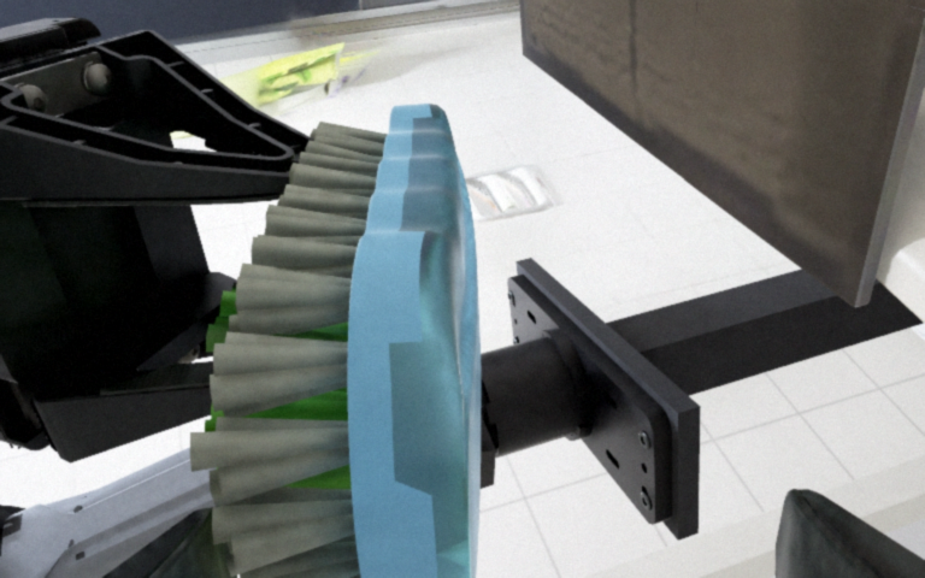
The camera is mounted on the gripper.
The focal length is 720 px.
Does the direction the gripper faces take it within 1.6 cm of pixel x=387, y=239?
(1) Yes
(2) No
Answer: 2
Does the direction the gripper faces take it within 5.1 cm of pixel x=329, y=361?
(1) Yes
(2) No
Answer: 1
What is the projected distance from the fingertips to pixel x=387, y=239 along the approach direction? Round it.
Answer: 2 cm.
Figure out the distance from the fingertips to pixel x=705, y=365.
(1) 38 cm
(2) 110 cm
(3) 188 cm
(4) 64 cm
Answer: 1
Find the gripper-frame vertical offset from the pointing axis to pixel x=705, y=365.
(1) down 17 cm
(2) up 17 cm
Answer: 1
